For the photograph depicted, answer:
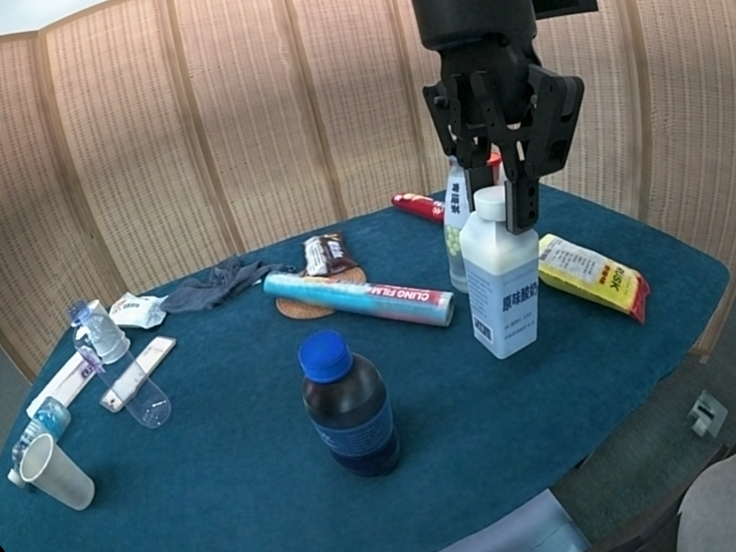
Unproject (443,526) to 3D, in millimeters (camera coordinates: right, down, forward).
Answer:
(59, 202, 200)

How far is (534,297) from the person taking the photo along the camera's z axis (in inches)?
9.28

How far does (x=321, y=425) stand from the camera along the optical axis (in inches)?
8.05

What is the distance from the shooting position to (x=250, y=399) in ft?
1.175

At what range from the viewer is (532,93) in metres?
0.145

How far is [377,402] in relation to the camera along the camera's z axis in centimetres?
20.6

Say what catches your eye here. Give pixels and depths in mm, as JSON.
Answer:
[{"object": "grey cloth", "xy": [211, 294], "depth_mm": 559}, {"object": "red snack packet", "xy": [413, 204], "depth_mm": 706}, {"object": "white bottle", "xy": [510, 297], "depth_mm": 226}, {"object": "dark bottle", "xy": [336, 408], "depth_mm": 195}, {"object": "yellow snack bag", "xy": [622, 281], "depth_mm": 337}, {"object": "plastic food wrap roll", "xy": [339, 291], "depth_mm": 449}]

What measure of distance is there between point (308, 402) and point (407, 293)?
233mm

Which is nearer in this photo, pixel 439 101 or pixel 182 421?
pixel 439 101

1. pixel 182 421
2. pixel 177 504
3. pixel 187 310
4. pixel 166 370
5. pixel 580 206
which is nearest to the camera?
pixel 177 504

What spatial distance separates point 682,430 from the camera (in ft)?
2.159

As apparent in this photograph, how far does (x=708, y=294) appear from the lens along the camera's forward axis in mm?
291

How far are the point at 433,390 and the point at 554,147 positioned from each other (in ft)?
0.858

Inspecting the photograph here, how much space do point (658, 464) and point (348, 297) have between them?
1160mm

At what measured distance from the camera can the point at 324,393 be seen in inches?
7.75

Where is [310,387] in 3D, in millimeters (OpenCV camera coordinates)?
(-38, 74, 204)

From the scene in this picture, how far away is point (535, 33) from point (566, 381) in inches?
12.42

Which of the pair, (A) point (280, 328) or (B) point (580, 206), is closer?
(A) point (280, 328)
